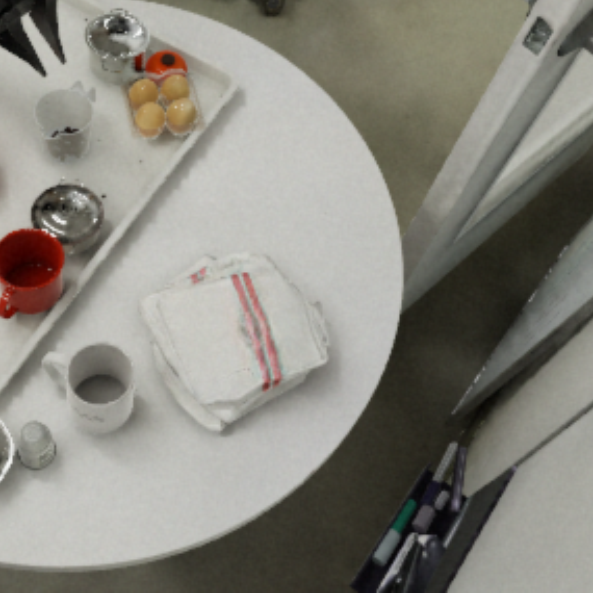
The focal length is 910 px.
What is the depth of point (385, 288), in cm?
128.6
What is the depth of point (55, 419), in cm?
112.3
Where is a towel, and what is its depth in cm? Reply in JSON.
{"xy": [217, 327], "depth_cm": 113.1}
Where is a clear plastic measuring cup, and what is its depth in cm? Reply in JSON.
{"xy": [73, 98], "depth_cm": 131.1}
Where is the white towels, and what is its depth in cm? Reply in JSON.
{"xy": [211, 267], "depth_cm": 120.3}
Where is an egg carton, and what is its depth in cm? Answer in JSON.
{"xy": [161, 98], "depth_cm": 132.7}
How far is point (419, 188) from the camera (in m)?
2.298
